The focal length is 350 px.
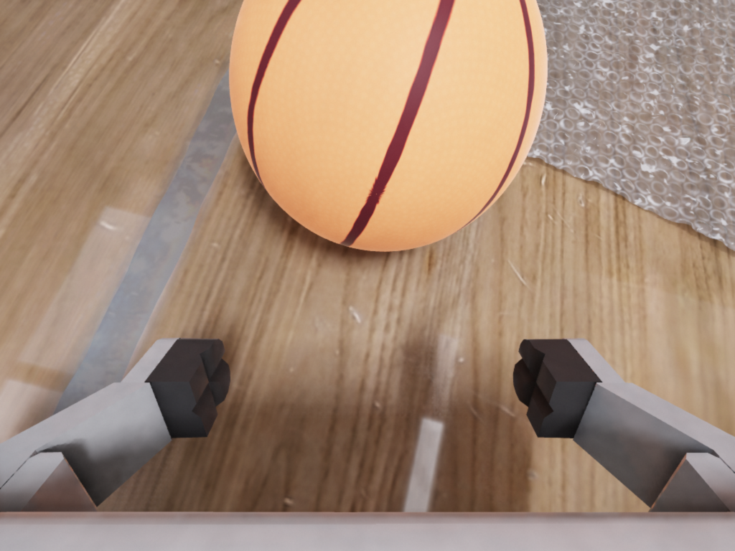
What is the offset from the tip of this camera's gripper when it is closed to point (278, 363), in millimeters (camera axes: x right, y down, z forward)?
(-42, 19, 67)

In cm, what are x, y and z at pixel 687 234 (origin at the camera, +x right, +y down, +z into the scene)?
(18.3, -2.4, 19.9)

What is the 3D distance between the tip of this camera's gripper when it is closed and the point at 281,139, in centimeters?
6.7

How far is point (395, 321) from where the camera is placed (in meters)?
0.171

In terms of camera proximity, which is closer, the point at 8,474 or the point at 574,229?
the point at 8,474

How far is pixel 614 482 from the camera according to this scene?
0.506 feet

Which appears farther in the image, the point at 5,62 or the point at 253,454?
the point at 5,62

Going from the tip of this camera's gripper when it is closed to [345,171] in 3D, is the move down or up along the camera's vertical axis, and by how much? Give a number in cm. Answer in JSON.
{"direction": "up", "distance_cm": 5.1}

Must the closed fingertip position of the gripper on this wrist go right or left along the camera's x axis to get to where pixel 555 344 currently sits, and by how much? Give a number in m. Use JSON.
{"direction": "right", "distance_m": 0.044}

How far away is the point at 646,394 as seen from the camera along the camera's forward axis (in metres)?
0.070

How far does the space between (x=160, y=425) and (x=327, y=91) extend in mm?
89

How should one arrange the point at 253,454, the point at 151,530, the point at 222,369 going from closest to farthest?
the point at 151,530 < the point at 222,369 < the point at 253,454

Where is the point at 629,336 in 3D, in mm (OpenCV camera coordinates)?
(133, 31, 177)

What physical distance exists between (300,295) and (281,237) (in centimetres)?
3.3

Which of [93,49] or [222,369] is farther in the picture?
[93,49]

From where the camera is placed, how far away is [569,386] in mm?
74

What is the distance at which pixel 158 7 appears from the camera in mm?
229

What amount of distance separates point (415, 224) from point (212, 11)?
0.230 meters

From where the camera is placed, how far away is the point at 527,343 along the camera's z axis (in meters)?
0.087

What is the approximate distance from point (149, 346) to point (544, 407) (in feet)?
0.530

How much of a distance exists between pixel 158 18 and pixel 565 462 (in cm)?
34.3

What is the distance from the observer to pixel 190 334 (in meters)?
0.163

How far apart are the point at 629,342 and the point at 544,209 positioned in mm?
81

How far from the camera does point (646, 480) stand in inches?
2.70

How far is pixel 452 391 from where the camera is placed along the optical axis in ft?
0.532

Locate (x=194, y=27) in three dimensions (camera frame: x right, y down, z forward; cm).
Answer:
(-11.2, -16.1, 22.6)

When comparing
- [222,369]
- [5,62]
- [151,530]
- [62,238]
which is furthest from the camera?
[5,62]
